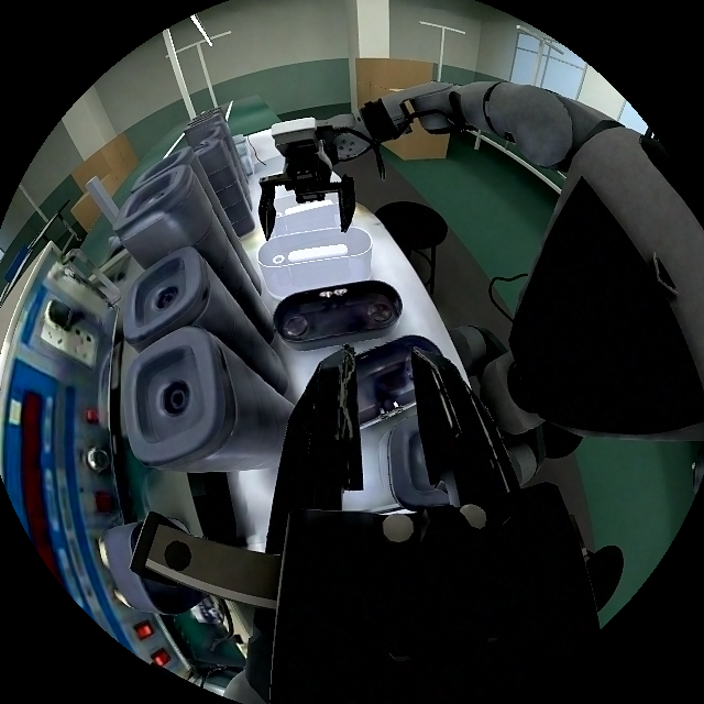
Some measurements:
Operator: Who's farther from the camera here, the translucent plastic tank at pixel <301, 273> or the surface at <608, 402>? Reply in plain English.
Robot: Of the pair the translucent plastic tank at pixel <301, 273> and the surface at <608, 402>, the one farther out is the translucent plastic tank at pixel <301, 273>.
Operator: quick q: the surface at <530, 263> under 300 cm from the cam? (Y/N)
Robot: Y
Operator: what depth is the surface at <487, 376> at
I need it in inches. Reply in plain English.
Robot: The depth of the surface at <487, 376> is 14.8 in.
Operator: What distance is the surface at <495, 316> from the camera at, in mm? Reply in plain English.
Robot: From the viewpoint of this photo, the surface at <495, 316> is 1232 mm away.
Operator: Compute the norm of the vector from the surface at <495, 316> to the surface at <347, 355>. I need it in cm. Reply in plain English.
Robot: The Euclidean distance from the surface at <495, 316> to the surface at <347, 355> measures 139.7 cm.
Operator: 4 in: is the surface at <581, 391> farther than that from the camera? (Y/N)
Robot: Y
